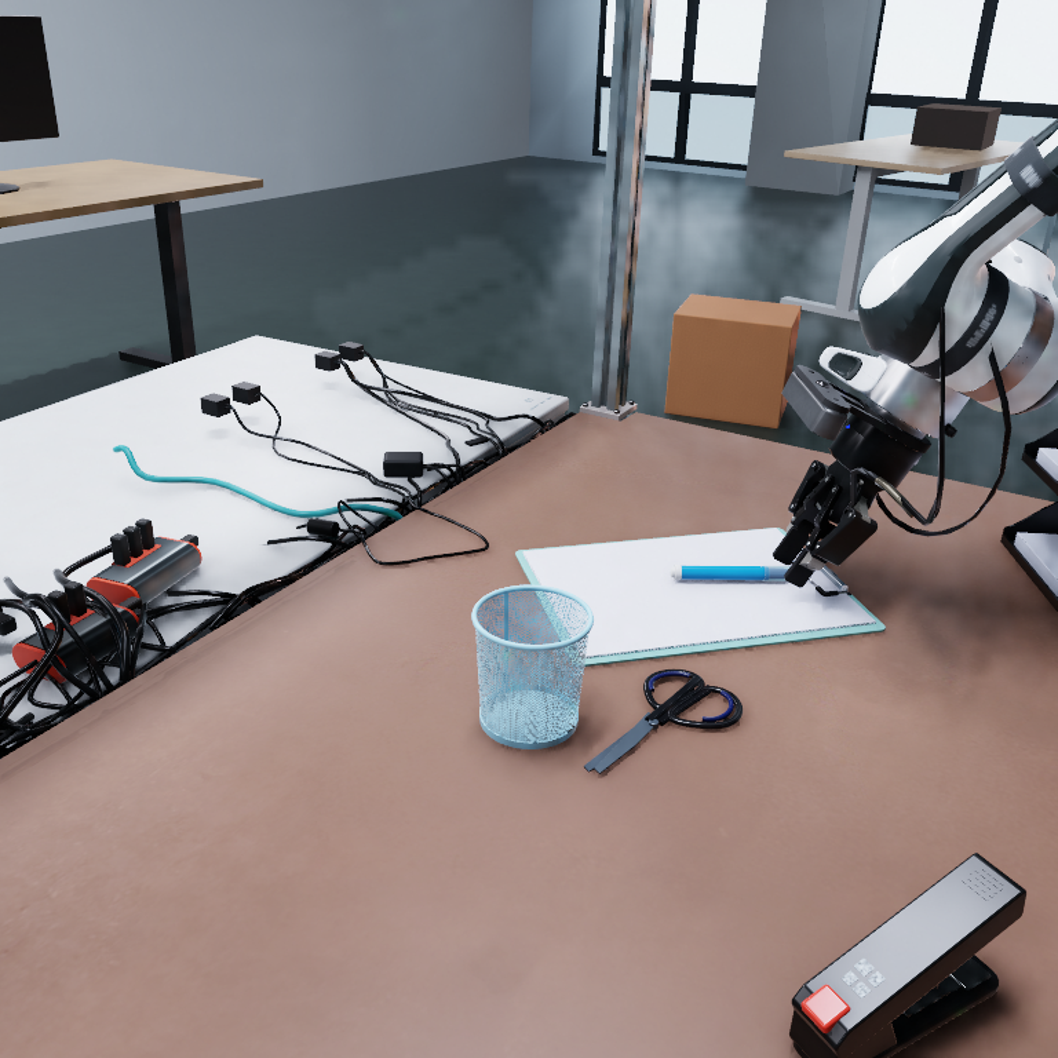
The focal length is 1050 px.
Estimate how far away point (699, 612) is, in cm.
101.5
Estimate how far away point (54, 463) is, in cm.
132.7
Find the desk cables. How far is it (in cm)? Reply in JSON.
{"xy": [412, 462], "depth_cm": 131.1}
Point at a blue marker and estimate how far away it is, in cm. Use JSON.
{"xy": [751, 571], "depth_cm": 106.6}
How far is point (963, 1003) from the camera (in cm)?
61.4
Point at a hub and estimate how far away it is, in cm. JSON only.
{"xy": [143, 568], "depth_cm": 102.5}
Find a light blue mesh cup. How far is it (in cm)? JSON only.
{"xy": [515, 725], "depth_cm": 81.5}
